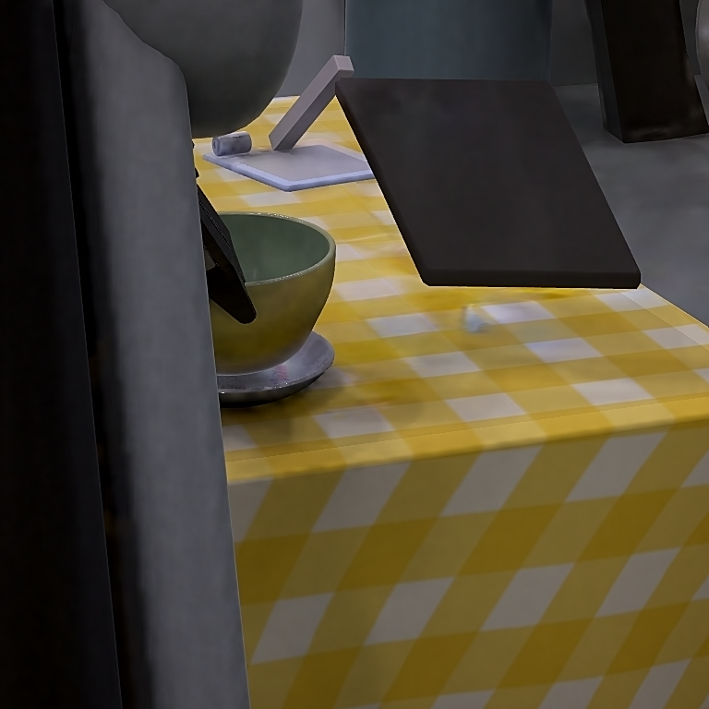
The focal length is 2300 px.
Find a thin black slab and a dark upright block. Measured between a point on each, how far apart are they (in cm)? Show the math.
Thin black slab: at (522, 185), depth: about 104.0 cm
Dark upright block: at (632, 109), depth: about 279.9 cm
Difference in the image plane: about 34.3 cm
Depth difference = 279.9 - 104.0 = 175.9 cm
Distance = sqrt(difference in the image plane^2 + depth difference^2) = sqrt(34.3^2 + 175.9^2) = 179.2 cm
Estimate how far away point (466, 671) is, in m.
1.007
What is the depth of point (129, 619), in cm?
55.0
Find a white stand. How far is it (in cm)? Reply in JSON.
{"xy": [286, 156], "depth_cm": 136.7}
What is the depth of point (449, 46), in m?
2.451
